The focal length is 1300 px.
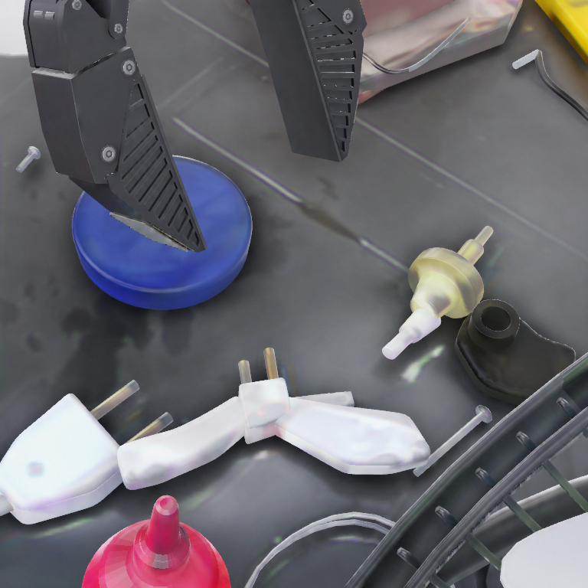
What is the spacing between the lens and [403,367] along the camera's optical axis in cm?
48.6

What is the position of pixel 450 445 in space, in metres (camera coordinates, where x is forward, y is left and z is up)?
(0.462, -0.056, -0.054)

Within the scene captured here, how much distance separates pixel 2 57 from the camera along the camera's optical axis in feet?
1.876

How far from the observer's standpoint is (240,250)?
1.632 feet

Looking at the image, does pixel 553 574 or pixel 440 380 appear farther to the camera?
pixel 440 380

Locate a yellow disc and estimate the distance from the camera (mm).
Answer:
(436, 297), 482 mm

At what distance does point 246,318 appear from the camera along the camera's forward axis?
0.495 m

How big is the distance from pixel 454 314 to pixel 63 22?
191 millimetres

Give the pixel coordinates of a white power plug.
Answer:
(65, 440)

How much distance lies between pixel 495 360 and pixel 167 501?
0.205 m

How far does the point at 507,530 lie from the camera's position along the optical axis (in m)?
0.372

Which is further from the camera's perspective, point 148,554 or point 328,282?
point 328,282

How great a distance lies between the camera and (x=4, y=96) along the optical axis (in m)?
0.558

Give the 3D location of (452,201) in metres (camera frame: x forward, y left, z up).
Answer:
(0.536, -0.065, 0.038)

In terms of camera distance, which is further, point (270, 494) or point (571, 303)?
point (571, 303)

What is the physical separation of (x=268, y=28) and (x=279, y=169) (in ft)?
0.289

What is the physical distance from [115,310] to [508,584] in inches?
8.83

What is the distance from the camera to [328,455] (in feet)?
1.458

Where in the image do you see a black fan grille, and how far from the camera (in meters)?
(416, 550), 0.337 meters

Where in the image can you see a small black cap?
[498, 374]

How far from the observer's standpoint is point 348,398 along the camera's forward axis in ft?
1.534
